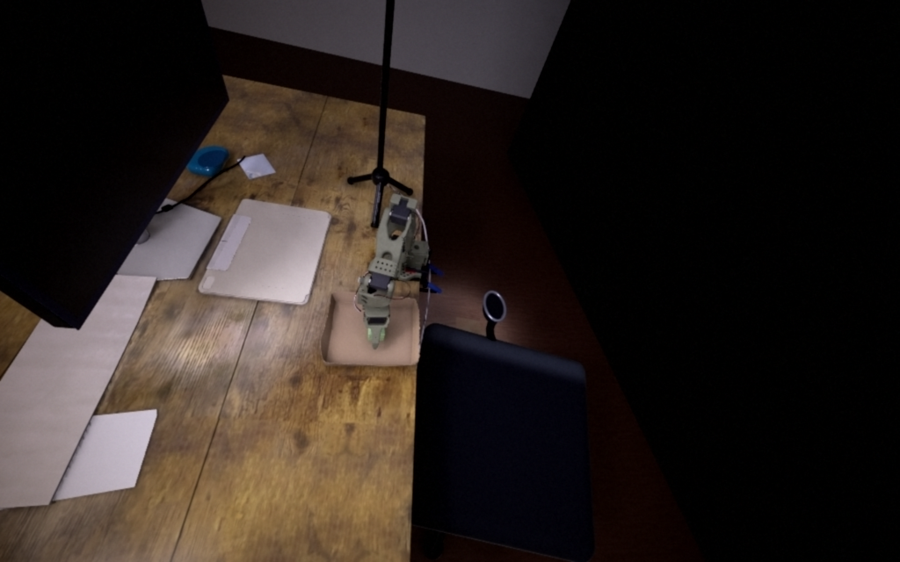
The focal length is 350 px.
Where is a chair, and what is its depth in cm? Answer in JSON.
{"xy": [486, 407], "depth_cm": 88.4}
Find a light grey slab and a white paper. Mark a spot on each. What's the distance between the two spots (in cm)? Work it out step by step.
Light grey slab: at (264, 248), depth ≈ 82.1 cm
White paper: at (103, 455), depth ≈ 55.7 cm
Difference across the image ≈ 36.8 cm
Depth difference = 82.1 - 55.7 = 26.4 cm
Straight-line distance = √(difference across the image² + depth difference²) = √(36.8² + 26.4²) = 45.3 cm
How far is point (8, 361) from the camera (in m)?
0.600
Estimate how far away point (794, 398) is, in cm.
95.0
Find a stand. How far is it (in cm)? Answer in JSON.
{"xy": [383, 178], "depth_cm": 91.2}
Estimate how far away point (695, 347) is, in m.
1.204
